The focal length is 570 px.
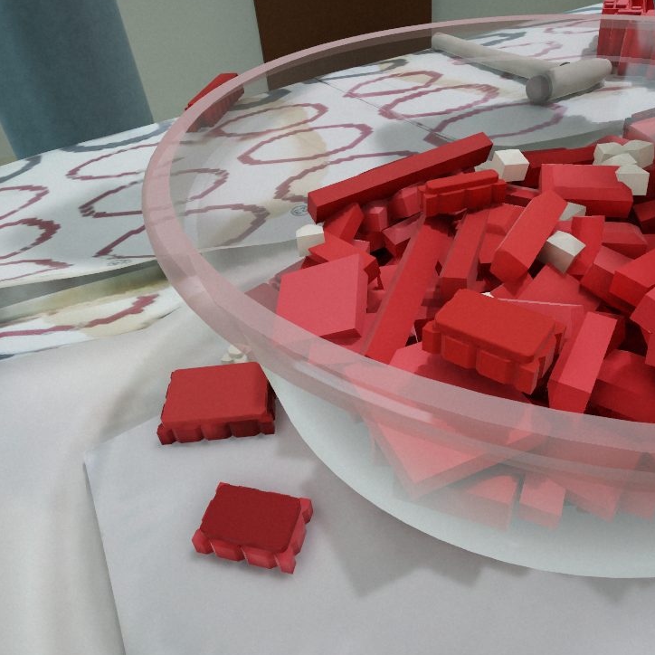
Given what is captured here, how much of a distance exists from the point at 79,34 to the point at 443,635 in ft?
2.063

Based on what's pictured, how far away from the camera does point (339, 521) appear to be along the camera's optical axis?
0.137 metres

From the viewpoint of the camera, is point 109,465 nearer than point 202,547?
No

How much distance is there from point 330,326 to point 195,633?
75 millimetres

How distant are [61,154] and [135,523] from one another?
0.278 metres

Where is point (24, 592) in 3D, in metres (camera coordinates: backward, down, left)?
(-0.135, 0.063, 0.071)

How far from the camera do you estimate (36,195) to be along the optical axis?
0.988 ft

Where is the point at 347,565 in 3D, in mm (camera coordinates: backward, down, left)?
(-128, 54, -5)

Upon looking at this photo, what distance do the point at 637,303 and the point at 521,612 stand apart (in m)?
0.071

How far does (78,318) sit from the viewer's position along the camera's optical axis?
197mm

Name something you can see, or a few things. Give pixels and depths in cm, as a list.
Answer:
- red brick (218,408): 15.9 cm

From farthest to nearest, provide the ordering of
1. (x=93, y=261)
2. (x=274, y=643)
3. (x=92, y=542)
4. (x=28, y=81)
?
(x=28, y=81), (x=93, y=261), (x=92, y=542), (x=274, y=643)

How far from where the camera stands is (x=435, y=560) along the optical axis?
127 mm

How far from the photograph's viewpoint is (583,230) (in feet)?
0.496

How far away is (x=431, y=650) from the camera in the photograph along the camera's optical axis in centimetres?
11.3

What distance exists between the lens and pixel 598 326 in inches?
4.82

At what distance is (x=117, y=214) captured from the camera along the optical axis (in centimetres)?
27.4

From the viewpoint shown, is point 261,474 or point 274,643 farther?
point 261,474
